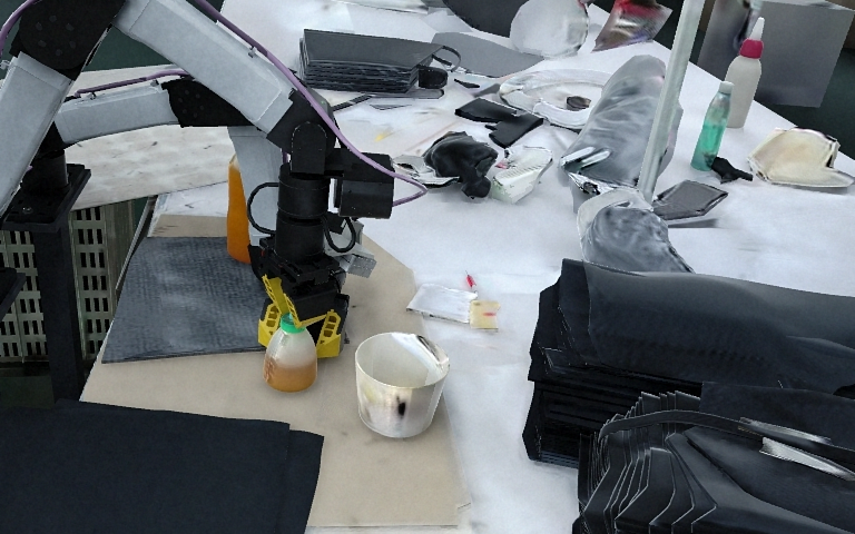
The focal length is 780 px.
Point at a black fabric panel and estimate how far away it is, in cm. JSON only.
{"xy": [297, 475], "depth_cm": 85.9}
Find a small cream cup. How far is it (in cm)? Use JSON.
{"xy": [406, 373], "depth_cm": 99.7}
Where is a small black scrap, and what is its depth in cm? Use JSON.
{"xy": [725, 166], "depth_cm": 189.1}
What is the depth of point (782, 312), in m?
0.95
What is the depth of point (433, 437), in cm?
94.4
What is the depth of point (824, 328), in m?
0.94
